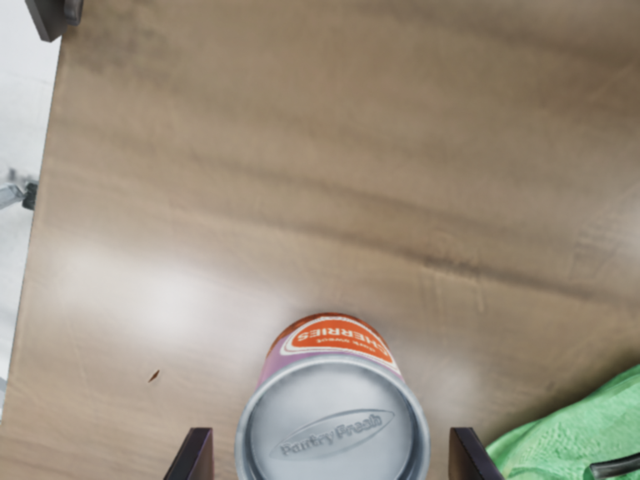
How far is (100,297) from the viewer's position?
182 millimetres

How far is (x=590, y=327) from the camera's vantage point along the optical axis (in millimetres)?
181

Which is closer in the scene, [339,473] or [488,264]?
[339,473]

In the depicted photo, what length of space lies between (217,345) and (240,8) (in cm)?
14.8

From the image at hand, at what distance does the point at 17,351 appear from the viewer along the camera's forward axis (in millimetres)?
186

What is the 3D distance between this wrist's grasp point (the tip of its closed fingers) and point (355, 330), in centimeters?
4.0

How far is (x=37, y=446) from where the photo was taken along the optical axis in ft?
0.627

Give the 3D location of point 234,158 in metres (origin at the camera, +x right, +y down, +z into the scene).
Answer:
(-0.038, -0.036, 0.174)

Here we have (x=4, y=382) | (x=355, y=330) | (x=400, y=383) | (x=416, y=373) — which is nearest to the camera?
(x=400, y=383)

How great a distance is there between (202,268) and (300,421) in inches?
3.14

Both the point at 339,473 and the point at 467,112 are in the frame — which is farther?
the point at 467,112

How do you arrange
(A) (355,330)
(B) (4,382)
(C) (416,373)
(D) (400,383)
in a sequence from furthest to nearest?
(B) (4,382) → (C) (416,373) → (A) (355,330) → (D) (400,383)

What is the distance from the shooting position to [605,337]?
181 millimetres

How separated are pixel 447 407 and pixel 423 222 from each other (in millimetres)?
88

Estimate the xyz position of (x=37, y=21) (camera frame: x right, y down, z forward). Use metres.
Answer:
(-0.111, -0.086, 0.156)

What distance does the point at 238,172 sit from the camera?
17.5 centimetres

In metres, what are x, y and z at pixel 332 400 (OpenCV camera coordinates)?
(0.004, 0.056, 0.139)

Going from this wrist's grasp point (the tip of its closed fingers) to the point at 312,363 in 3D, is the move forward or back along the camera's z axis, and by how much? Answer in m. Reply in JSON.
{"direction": "back", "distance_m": 0.025}

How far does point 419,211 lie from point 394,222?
12 millimetres

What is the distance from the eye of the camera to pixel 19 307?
18.3cm

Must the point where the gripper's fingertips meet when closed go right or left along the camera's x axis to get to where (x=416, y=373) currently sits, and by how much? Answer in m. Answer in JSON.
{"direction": "right", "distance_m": 0.041}

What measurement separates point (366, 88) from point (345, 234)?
0.064 metres

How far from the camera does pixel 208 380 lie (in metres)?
0.186

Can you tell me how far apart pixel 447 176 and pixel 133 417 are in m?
0.184

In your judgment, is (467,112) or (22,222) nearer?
(467,112)

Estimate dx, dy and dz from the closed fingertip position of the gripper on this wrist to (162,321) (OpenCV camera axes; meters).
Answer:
(-0.077, -0.038, 0.029)

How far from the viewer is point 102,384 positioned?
187 millimetres
